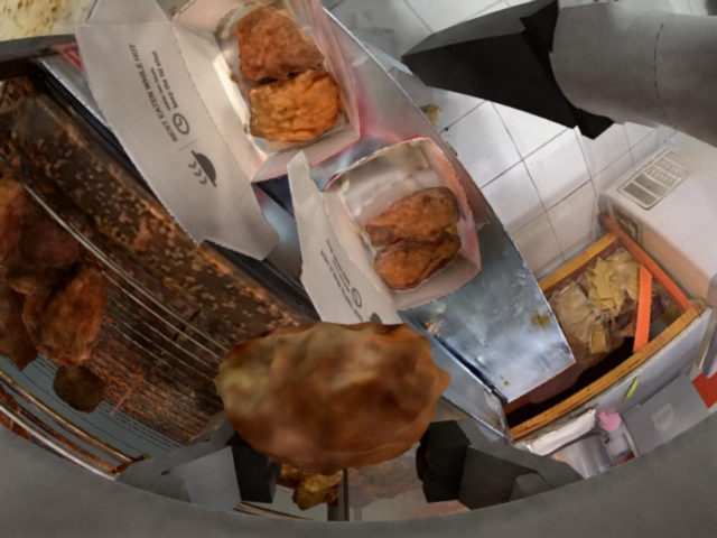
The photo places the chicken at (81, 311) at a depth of 180 mm.
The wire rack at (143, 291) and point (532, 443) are 1196 mm apart.
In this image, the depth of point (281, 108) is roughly 265 mm.
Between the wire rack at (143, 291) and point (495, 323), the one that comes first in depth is the wire rack at (143, 291).
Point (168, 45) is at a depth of 187 mm.
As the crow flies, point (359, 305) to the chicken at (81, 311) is 248 mm.
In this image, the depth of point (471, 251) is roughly 378 mm.
